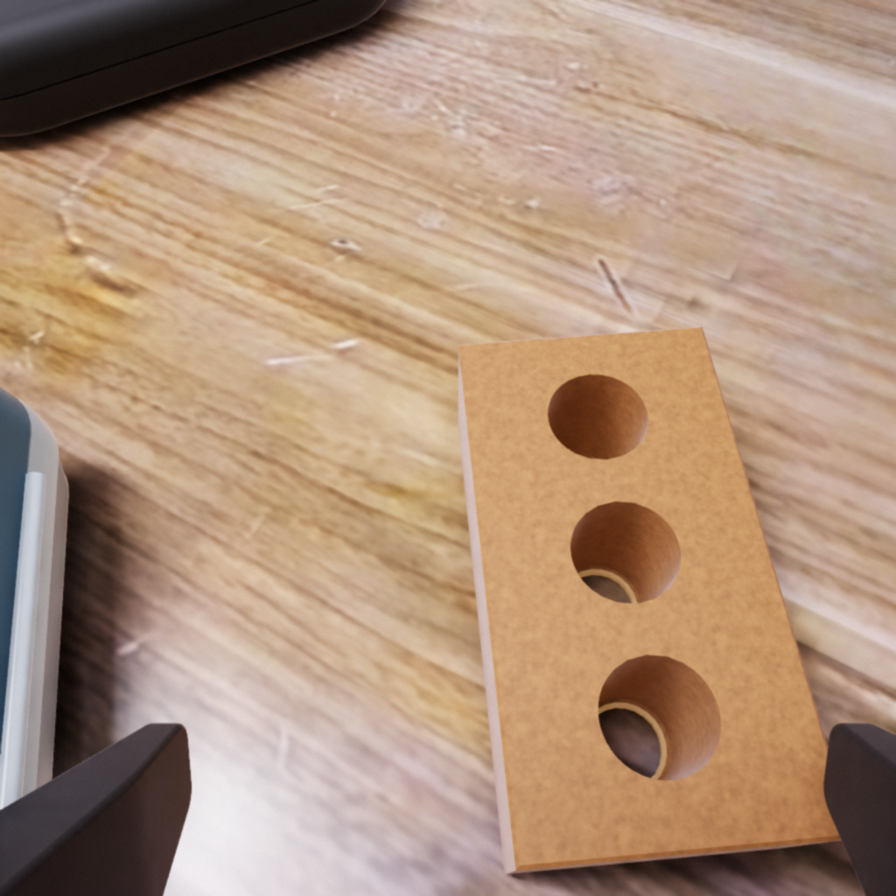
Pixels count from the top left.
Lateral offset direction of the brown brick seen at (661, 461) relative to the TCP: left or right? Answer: Right.
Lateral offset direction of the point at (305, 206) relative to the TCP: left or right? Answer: Left.
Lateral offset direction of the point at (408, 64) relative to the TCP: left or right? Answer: Left.
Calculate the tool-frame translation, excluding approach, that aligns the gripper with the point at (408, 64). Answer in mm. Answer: Left 20 millimetres / up 123 millimetres.
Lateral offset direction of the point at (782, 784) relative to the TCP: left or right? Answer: Right.
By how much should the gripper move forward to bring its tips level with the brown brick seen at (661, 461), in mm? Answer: Approx. 64 millimetres.
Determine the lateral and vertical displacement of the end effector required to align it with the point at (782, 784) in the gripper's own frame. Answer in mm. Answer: Right 45 millimetres / down 21 millimetres.
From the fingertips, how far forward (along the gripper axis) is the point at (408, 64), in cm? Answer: Approx. 20.4 centimetres.
